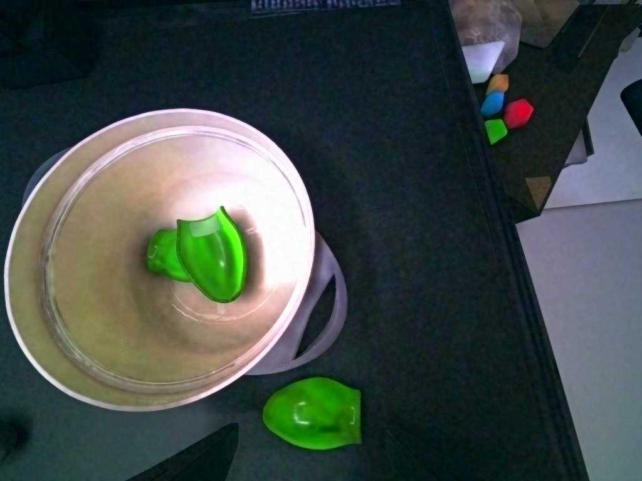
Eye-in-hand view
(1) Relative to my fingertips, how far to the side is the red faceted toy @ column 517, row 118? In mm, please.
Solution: 234 millimeters to the right
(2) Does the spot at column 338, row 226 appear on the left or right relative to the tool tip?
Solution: right
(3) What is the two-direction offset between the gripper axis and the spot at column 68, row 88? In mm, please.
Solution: 188 millimeters to the left; 213 millimeters up
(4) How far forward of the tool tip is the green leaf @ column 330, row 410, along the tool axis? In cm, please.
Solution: roughly 0.5 centimeters
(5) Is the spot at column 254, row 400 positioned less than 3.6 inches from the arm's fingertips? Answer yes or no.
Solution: yes
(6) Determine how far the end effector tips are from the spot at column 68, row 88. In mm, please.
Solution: roughly 289 millimeters
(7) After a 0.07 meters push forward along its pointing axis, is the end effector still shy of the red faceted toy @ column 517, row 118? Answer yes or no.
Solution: yes
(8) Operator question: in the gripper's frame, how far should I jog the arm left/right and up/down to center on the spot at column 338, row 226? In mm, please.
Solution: 16 millimeters to the right; 105 millimeters up
